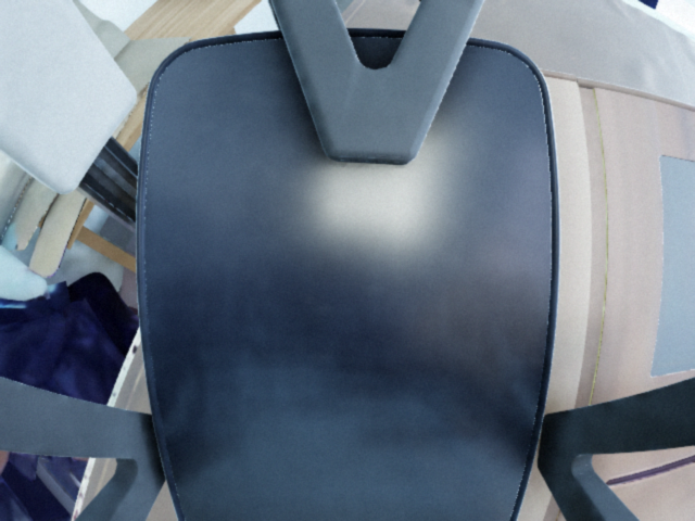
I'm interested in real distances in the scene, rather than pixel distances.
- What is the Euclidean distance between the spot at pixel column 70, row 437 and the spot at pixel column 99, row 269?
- roughly 59.5 inches
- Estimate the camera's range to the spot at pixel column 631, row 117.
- roughly 2.5 inches
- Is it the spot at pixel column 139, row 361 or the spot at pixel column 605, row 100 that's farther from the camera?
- the spot at pixel column 139, row 361
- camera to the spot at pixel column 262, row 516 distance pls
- roughly 2.4 inches
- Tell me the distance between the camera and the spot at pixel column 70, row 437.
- roughly 1.5 inches
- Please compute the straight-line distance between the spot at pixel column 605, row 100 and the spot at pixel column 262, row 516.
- roughly 4.8 inches
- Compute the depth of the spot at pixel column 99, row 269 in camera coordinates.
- roughly 47.5 inches
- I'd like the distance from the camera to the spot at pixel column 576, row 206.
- roughly 2.7 inches
